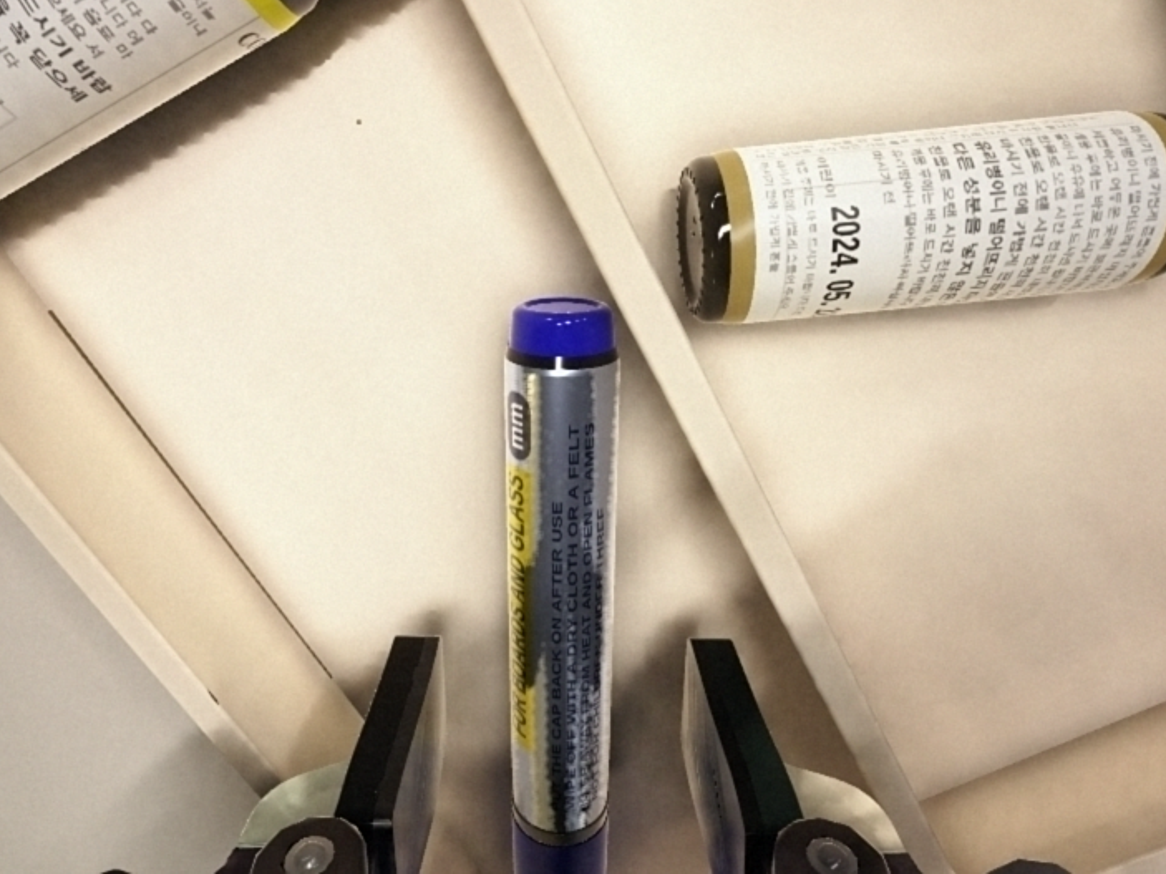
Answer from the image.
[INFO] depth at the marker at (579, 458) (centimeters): 10.8
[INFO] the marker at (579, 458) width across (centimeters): 1.7
